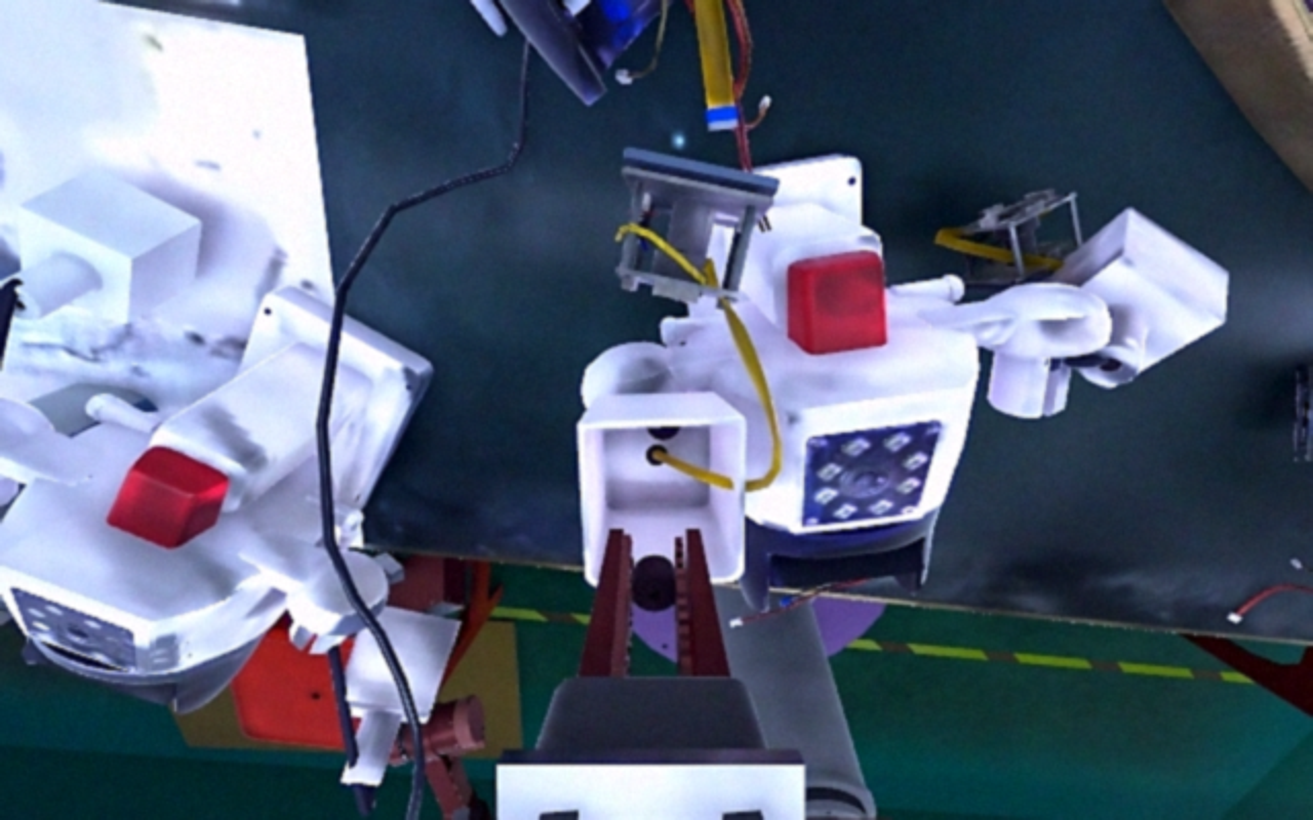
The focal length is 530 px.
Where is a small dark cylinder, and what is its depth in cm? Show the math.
Position in the image: (651, 585)
Edge pixels: (653, 556), (653, 612)
Span in pixels = 612 - 556 = 56 px
Actual span: about 1.5 cm
Distance from the camera = focal length * actual span / span in pixels = 530 * 1.5 / 56 = 14.2 cm
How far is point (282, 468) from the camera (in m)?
0.283
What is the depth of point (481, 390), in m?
0.379
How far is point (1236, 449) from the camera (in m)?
0.401
